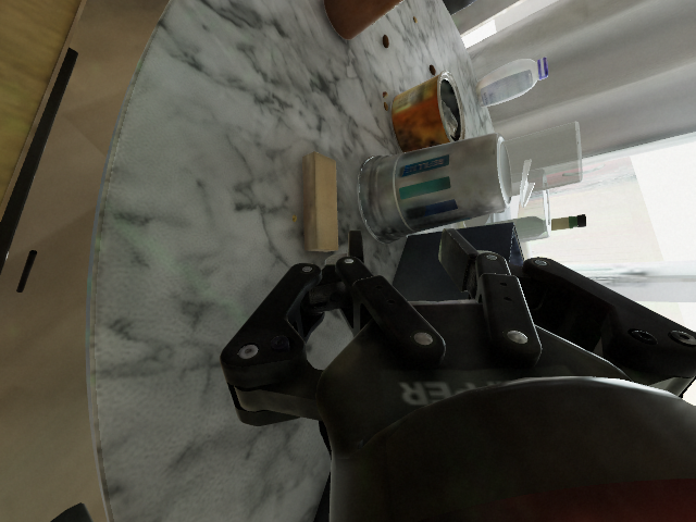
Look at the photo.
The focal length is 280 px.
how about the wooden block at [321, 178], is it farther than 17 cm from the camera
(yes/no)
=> yes
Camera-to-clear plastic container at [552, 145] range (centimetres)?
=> 19.4
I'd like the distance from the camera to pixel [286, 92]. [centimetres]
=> 21.5
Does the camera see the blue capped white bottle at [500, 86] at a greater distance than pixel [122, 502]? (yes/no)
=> yes
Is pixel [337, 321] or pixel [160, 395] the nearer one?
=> pixel [160, 395]
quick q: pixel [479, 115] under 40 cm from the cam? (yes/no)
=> no
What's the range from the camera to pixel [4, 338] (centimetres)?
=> 56.7
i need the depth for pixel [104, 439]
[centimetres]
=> 12.3
